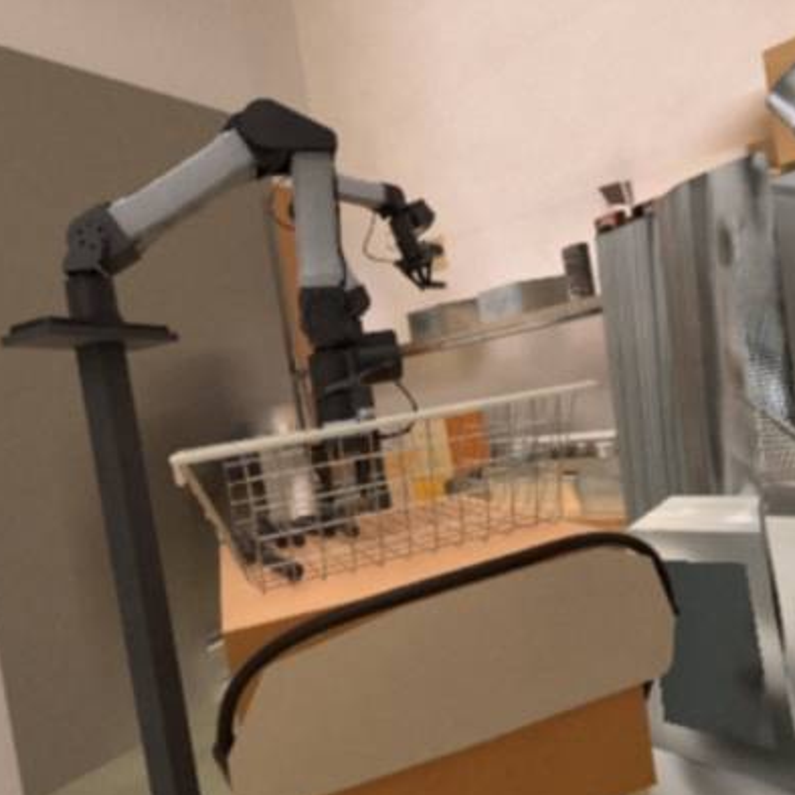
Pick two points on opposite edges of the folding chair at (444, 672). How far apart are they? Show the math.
True size ≈ 44.1 cm
Edges: (216, 764), (671, 582)
Size in pixels = √((671 - 216)² + (764 - 582)²) = 490 px
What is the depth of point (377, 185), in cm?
152.2
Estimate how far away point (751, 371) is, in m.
0.746
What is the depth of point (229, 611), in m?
0.578
